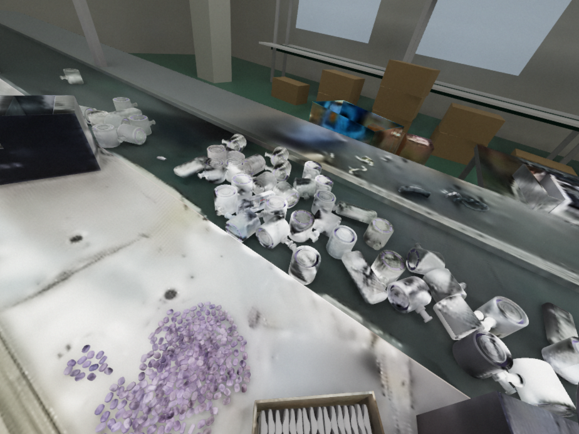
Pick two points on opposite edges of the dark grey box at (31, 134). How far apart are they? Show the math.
True span ≈ 18.9 cm
Edge pixels: (26, 95), (38, 179)
Span in the image = √((38 - 26)² + (179 - 95)²) = 85 px
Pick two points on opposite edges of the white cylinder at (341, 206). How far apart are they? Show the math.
True span ≈ 16.0 cm
Edge pixels: (313, 201), (375, 212)
Span in the image = √((375 - 313)² + (212 - 201)²) = 63 px
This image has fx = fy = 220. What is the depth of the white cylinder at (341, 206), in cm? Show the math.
Distance from the camera = focal length × true span / span in the image = 220 × 16.0 / 63 = 55.9 cm
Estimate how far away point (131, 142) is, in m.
0.681
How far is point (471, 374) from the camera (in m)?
0.335
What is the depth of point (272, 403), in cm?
22.4
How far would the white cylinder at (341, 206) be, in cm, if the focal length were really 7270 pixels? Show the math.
Distance from the camera = focal length × true span / span in the image = 7270 × 16.0 / 63 = 1846.3 cm
